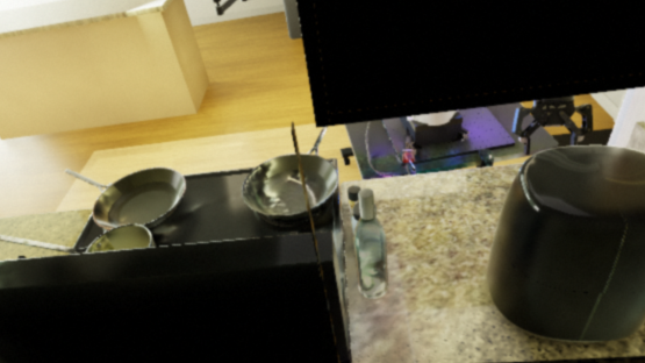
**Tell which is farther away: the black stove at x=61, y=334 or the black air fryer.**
The black stove

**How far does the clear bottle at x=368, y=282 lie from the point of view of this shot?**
Approx. 969 mm

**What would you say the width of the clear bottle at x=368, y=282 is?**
Approx. 65 mm

